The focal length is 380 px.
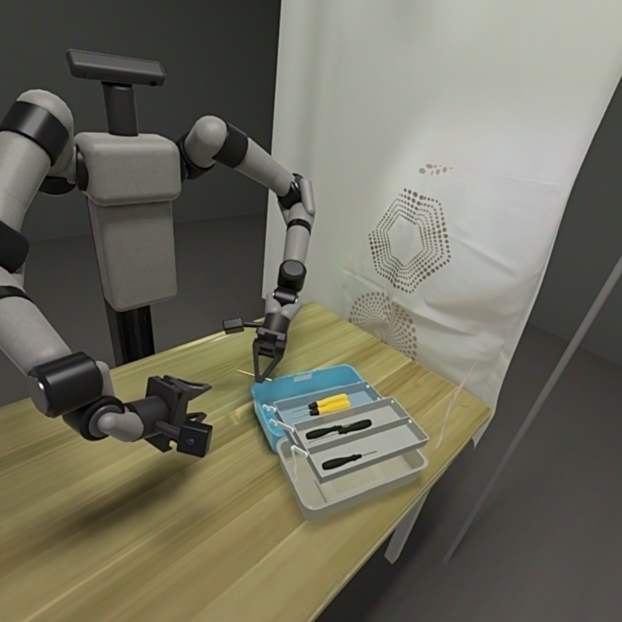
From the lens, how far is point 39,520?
2.050ft

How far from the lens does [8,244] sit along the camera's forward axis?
0.548 meters

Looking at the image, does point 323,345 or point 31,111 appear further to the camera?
point 323,345

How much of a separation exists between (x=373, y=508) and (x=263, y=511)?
209 millimetres

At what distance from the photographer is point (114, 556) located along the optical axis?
0.595 m

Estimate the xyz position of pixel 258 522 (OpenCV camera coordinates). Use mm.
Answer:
(-93, 374, 668)

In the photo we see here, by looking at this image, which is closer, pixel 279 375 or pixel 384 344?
pixel 279 375

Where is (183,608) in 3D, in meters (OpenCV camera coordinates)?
(-0.185, 0.432, 0.549)

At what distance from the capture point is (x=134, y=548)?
60.7 cm

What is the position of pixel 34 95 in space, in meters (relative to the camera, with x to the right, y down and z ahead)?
(-0.456, -0.356, 0.624)

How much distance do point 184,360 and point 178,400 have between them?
0.463 m

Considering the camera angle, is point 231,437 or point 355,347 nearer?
point 231,437

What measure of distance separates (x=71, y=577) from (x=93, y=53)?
0.893 m

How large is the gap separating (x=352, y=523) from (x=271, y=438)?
223mm

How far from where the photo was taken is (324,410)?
801mm

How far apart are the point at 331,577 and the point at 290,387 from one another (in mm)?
405

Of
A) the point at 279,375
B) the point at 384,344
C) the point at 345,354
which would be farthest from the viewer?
the point at 384,344

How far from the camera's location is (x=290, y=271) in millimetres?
854

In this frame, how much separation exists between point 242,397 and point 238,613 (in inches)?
17.33

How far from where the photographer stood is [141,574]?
57.8cm

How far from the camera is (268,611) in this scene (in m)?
0.558

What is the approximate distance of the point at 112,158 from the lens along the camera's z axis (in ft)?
2.484

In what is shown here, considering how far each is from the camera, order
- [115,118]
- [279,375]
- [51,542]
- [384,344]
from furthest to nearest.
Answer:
1. [384,344]
2. [279,375]
3. [115,118]
4. [51,542]
